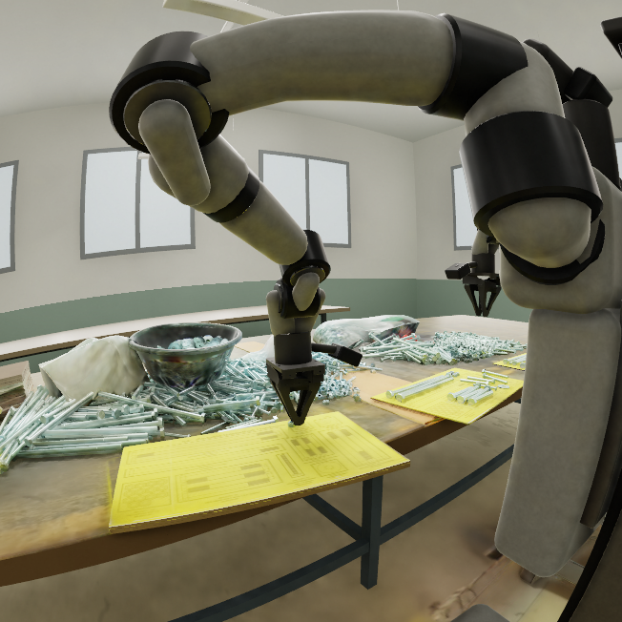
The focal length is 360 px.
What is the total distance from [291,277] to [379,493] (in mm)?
728

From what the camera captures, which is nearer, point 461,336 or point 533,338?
point 533,338

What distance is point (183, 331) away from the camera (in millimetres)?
860

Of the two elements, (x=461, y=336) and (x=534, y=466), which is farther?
(x=461, y=336)

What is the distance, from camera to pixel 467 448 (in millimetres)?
1893

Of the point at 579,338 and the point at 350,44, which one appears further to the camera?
the point at 579,338

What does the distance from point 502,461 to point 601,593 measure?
1.320m

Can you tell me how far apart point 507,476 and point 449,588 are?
34.22 inches

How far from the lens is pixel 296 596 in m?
0.899

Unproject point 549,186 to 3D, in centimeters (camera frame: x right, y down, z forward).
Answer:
(13.4, -7.9, 17.2)

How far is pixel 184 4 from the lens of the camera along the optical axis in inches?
27.25

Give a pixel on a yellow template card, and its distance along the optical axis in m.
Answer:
(219, 477), 0.413 m

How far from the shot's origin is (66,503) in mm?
347

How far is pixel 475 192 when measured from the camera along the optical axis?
0.217m

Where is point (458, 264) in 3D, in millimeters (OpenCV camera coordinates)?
(316, -109, 747)

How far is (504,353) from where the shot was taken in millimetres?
1129

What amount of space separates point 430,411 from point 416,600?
2.469 ft

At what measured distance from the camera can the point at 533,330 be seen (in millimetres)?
286
